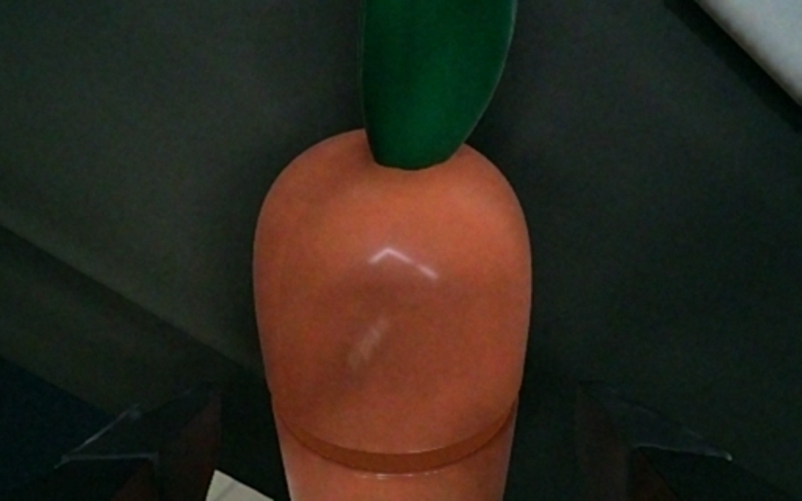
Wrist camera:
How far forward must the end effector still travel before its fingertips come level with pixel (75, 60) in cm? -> 1.0
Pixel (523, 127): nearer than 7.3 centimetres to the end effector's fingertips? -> yes
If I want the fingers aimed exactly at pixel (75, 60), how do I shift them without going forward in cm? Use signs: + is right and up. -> (-4.8, 5.5)
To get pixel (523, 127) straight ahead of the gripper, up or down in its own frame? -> up
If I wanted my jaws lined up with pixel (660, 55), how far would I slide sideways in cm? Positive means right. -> 3.9
